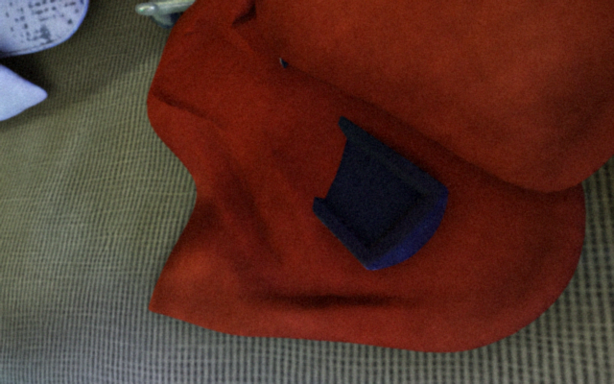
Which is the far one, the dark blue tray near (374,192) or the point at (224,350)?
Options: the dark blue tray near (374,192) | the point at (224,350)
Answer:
the point at (224,350)
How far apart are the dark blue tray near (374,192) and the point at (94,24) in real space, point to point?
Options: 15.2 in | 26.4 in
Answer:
15.2 in
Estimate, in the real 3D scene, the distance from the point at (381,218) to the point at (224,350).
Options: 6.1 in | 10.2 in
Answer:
6.1 in
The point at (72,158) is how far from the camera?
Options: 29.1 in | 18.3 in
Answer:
18.3 in
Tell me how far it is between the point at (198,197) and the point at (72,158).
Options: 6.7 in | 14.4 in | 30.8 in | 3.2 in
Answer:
6.7 in
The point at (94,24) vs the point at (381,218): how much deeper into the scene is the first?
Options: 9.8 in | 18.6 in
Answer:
9.8 in
